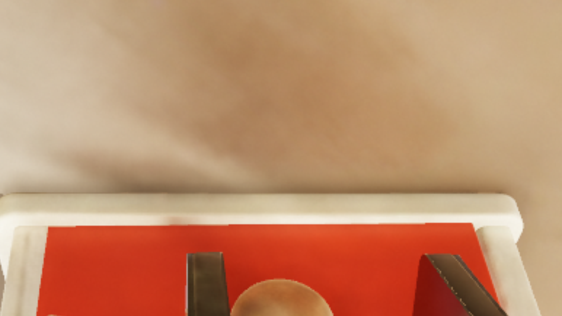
- lateral move to align with the wooden box near 25,257: Left: 69 mm.
- fingertips to point 335,166: Right: 13 mm, up: 11 mm, forward: 53 mm.
- the wooden box near 25,257 offset from the jaw tips along pointing direction: 40 mm.
